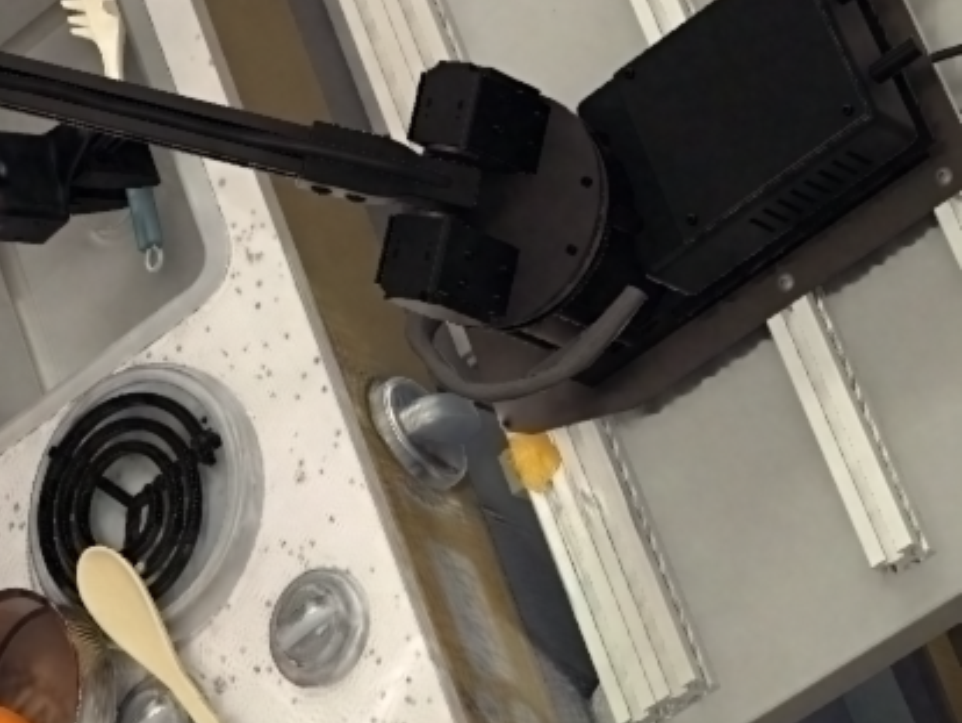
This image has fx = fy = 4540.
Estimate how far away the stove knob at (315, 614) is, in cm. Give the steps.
Real size ≈ 3.5 cm
Edges: (293, 660), (329, 588)
Apparent size = √((329 − 293)² + (660 − 588)²) = 80 px
Distance = focal length × real size / apparent size = 4540 × 3.5 / 80 = 198.6 cm
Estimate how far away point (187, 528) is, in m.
2.038
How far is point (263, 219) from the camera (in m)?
2.077
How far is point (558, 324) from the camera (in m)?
1.843
